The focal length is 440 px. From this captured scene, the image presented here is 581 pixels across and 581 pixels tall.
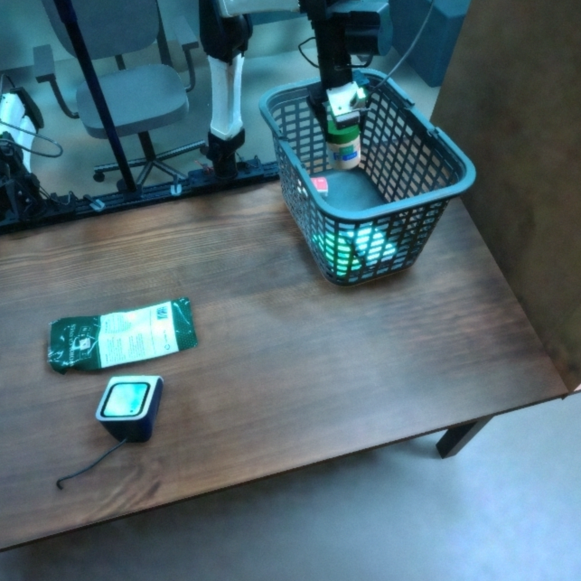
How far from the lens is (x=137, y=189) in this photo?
1163 mm

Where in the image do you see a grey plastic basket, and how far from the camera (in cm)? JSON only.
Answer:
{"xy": [355, 199], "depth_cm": 112.9}

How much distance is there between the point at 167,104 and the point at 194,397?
1.52 meters

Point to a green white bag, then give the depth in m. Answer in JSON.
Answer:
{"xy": [79, 347], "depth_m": 0.879}

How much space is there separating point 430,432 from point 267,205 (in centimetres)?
66.5

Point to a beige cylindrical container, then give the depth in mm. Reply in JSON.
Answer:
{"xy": [341, 159], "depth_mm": 900}

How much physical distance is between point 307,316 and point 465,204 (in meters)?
0.52

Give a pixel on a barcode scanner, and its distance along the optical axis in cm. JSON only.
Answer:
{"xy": [144, 393], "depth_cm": 79.8}

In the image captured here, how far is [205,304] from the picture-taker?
0.98 m

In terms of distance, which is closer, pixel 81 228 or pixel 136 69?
pixel 81 228

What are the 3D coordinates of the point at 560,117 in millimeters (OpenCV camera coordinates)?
(472, -302, 803)

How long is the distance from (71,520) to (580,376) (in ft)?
3.00

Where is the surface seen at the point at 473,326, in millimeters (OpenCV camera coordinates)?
(377, 75, 936)

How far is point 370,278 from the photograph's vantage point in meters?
0.97

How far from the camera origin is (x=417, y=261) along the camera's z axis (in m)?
1.04

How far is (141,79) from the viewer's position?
205.0cm

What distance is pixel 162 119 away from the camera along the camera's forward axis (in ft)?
6.20

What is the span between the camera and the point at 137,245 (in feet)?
3.56

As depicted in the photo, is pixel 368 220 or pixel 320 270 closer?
pixel 368 220

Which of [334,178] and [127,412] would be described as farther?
[334,178]

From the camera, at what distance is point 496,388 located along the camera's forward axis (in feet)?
2.81
